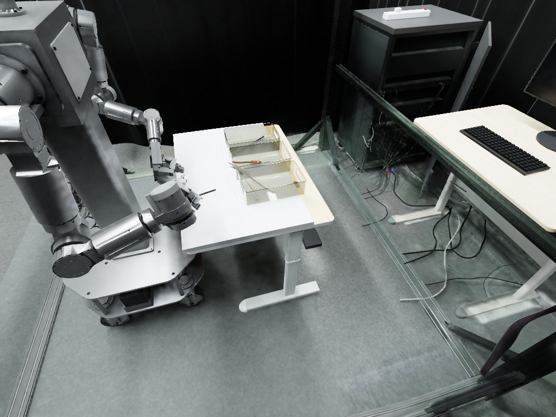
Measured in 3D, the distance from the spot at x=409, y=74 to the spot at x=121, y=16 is 1.98 m.
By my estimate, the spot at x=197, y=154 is 1.42 m from the camera.
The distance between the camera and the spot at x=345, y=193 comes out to 2.20 m.
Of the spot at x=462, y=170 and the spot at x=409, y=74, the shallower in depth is the spot at x=462, y=170.
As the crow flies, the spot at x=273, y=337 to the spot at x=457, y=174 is 1.12 m.
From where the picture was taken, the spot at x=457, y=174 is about 1.18 m away.
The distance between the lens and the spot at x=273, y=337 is 1.41 m.
